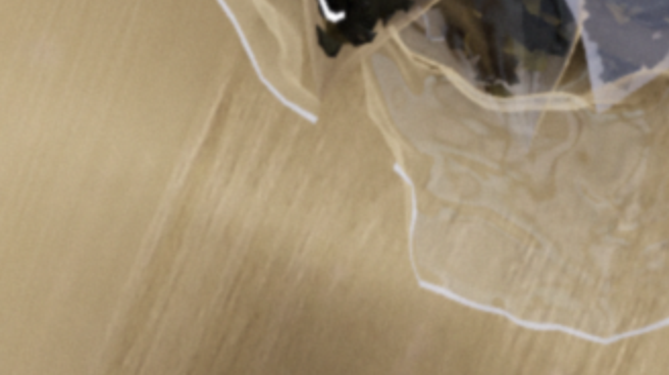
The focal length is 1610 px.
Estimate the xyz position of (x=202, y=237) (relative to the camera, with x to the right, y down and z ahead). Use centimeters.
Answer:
(-2.4, 0.9, 29.0)

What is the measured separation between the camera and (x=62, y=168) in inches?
11.48

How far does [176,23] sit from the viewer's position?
29.4 centimetres

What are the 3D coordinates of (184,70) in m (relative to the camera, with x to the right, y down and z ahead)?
(-0.027, -0.021, 0.293)

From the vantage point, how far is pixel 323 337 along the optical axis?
0.29 metres

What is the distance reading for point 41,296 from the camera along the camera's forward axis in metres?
0.29

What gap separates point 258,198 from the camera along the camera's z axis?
0.953ft

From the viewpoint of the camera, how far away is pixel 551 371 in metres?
0.29

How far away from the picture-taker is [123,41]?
0.964ft

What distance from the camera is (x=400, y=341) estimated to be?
0.29 metres
